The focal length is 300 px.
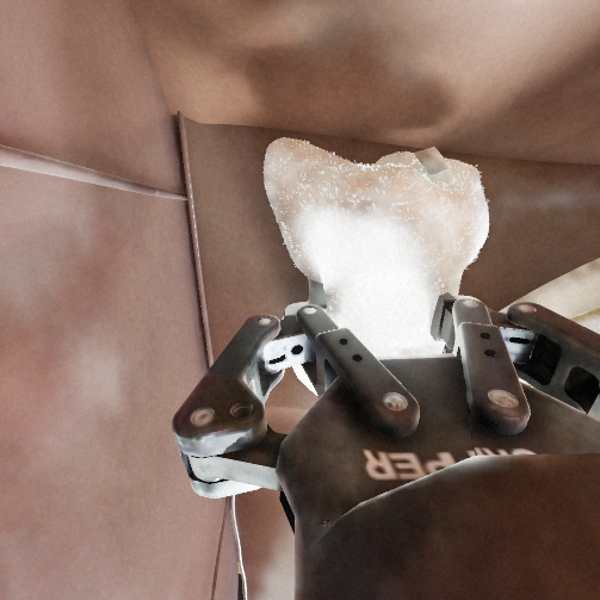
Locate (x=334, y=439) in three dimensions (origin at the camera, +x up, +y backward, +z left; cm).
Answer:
(-3.3, -7.3, -0.8)

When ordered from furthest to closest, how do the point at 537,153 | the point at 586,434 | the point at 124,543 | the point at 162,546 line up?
the point at 537,153 → the point at 162,546 → the point at 124,543 → the point at 586,434

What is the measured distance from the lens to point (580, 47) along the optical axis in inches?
5.20

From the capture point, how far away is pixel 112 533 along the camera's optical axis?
0.326 ft

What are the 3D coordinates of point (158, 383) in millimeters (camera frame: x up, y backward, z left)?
(-39, -140, 66)

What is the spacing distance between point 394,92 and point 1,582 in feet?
0.751

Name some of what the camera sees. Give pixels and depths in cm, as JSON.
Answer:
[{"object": "white stuffed toy", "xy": [426, 222], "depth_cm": 11.5}]

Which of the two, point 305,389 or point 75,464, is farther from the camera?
point 305,389

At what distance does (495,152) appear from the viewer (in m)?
0.213

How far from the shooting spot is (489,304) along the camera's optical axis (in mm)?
232

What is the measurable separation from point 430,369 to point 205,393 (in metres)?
0.067

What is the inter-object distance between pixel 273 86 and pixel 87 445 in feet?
0.608

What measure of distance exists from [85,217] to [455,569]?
11.4 centimetres

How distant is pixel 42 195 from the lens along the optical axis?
76mm

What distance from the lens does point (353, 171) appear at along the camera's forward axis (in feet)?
0.429

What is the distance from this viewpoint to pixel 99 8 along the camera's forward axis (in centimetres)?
10.9

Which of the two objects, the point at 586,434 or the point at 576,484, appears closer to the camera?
the point at 576,484

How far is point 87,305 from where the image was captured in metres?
0.091
